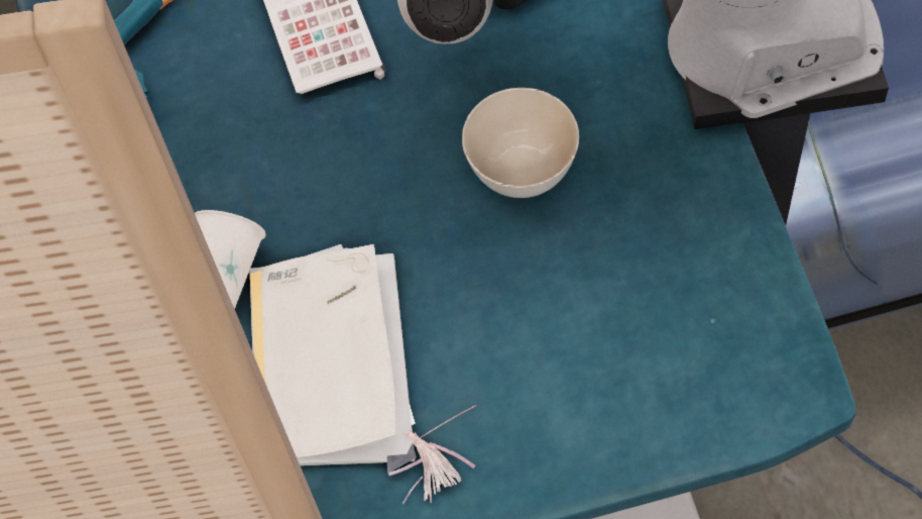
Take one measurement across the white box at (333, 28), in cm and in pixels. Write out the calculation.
Real span ~ 9.5 cm
Endpoints: (280, 48), (363, 17)
Span in the image = sqrt((363 - 280)**2 + (48 - 17)**2) = 89 px
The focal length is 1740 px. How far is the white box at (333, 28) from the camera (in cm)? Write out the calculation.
Distance from the camera = focal length * real span / span in the image = 1740 * 9.5 / 89 = 185.7 cm
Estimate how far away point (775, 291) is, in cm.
171.8
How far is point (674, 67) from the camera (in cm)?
185.6
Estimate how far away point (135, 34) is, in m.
1.908
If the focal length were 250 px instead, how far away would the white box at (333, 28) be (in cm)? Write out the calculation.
Distance from the camera = focal length * real span / span in the image = 250 * 9.5 / 89 = 26.7 cm
